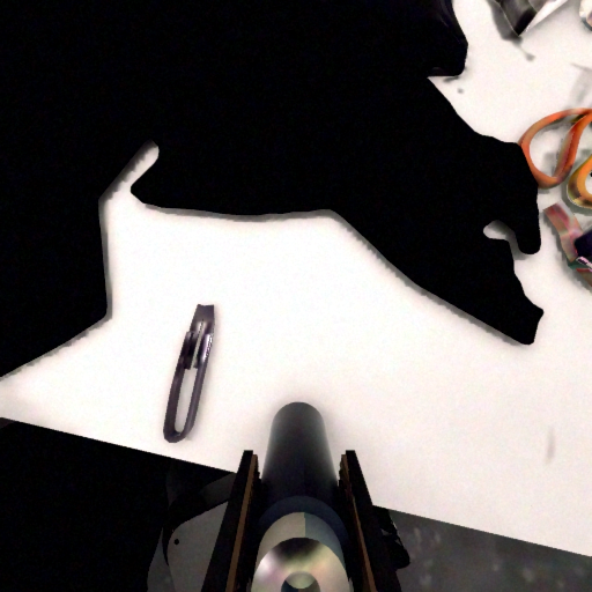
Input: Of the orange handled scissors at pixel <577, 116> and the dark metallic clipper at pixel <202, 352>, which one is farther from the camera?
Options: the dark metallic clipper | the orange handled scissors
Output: the orange handled scissors
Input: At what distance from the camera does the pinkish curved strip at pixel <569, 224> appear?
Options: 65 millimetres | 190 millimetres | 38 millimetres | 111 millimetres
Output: 190 millimetres
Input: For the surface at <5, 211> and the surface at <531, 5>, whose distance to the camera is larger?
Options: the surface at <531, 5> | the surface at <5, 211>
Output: the surface at <531, 5>
